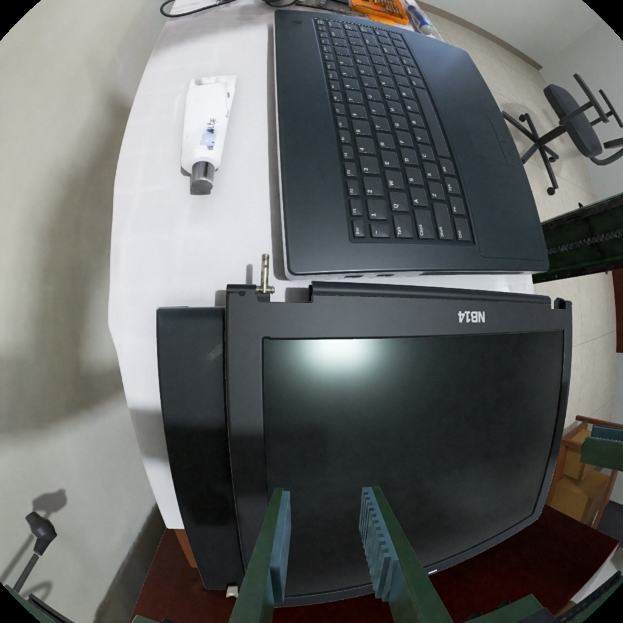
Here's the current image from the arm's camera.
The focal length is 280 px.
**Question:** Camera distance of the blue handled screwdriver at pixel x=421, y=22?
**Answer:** 239 mm

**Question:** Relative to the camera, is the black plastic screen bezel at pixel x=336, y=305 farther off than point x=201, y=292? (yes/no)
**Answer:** No

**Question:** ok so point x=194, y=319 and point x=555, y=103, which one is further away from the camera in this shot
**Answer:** Point x=555, y=103

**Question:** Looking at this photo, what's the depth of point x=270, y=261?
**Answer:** 203 mm

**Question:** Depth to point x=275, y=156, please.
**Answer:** 208 mm

